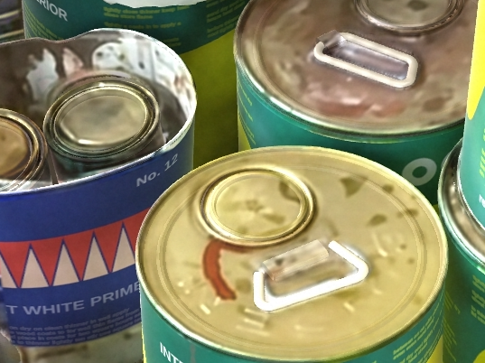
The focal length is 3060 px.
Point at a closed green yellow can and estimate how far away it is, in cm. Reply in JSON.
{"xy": [311, 306], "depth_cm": 163.4}
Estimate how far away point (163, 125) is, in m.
1.87
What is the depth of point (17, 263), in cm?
179.5
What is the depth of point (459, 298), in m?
1.69
